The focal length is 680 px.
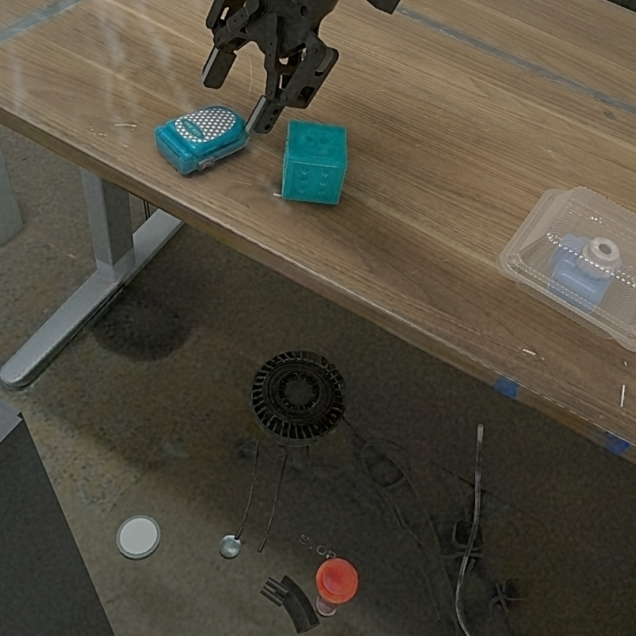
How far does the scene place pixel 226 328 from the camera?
160.2cm

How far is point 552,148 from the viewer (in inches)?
30.07

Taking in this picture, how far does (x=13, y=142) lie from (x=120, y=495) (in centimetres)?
106.1

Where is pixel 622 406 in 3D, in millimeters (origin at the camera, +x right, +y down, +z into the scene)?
(258, 75, 569)

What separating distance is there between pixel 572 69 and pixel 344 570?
2.526 ft

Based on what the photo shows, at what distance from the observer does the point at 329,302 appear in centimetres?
169.0

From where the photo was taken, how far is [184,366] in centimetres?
152.7

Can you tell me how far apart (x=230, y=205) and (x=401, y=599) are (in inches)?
37.70

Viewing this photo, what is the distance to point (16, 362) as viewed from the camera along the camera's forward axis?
56.52 inches

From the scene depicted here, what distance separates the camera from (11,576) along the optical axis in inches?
24.60

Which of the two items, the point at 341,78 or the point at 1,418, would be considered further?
the point at 341,78

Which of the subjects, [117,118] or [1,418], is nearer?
[1,418]

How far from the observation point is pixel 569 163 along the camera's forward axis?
75.2 cm

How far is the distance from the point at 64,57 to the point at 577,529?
1310 millimetres

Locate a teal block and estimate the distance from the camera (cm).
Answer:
(324, 160), 61.3 cm

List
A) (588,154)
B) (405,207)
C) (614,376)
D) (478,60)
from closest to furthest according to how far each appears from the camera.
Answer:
1. (614,376)
2. (405,207)
3. (588,154)
4. (478,60)

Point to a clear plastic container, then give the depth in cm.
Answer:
(577, 273), 57.1 cm

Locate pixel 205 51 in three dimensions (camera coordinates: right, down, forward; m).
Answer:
(-0.129, -0.308, 0.771)

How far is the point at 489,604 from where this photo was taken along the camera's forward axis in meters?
1.312
